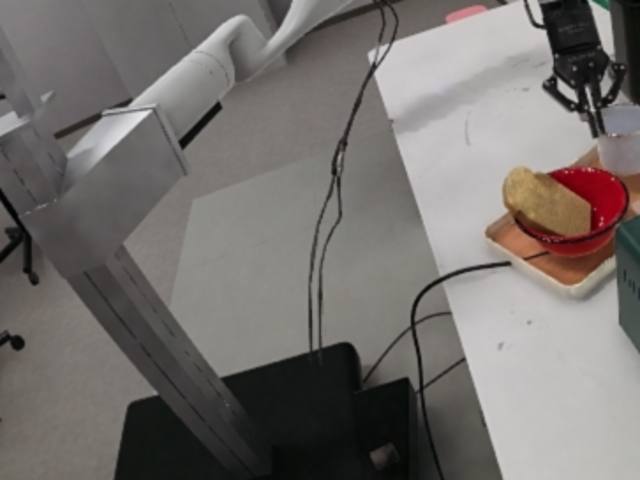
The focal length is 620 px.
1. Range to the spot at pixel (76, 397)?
1.80 m
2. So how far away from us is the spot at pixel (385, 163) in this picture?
2.18 m
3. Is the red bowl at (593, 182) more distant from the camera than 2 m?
no
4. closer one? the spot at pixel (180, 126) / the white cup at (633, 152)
the white cup at (633, 152)
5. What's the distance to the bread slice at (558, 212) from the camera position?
0.77 m
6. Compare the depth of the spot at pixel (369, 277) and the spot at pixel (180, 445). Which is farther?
the spot at pixel (369, 277)
